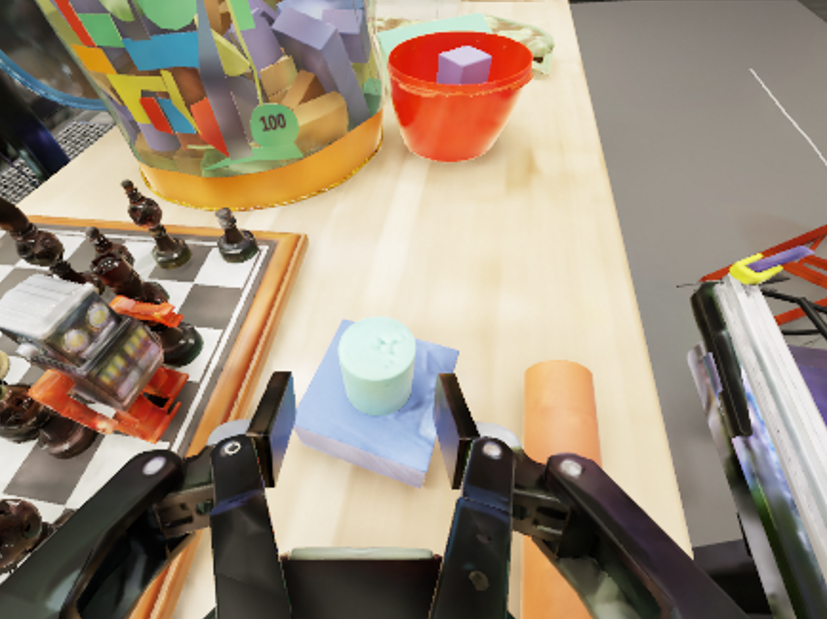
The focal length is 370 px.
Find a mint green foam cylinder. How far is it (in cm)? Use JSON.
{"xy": [383, 359], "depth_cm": 16.8}
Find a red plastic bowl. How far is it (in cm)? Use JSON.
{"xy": [462, 113], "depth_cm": 33.3}
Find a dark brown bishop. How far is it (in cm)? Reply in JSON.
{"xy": [48, 244], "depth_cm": 23.9}
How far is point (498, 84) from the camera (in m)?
0.317
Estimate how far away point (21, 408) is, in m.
0.172
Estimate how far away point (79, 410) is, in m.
0.167
